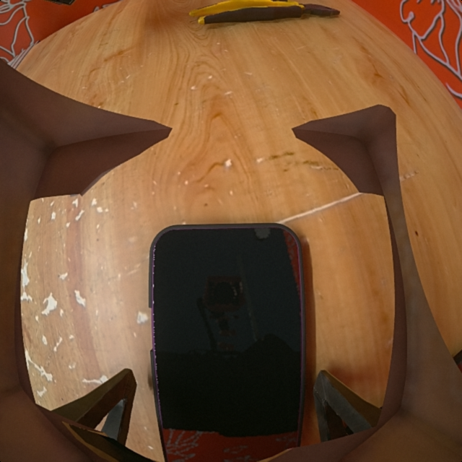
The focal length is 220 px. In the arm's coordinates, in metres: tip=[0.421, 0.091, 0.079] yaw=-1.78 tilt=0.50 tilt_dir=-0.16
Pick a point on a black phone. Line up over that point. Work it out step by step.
Black phone: pixel (232, 315)
Going straight down, the gripper lands at: (223, 384)
Offset right in the image ≈ 0.004 m
Offset up in the image ≈ 0.037 m
Image right, in the arm's axes = (cos(yaw), sin(yaw)) = (cos(-1.78), sin(-1.78)) = (-0.208, -0.978)
Image up, in the arm's axes = (-sin(yaw), cos(yaw)) = (0.978, -0.208)
Move = offset right * image right + offset up * image up = 0.004 * (-0.208, -0.978) + 0.037 * (0.978, -0.208) = (0.035, -0.012) m
Goal = tip + move = (0.421, 0.091) + (0.035, -0.012) = (0.456, 0.079) m
Length of the move = sqrt(0.035^2 + (-0.012)^2) = 0.037 m
Already lined up (within 0.02 m)? 0.037 >= 0.02, so no
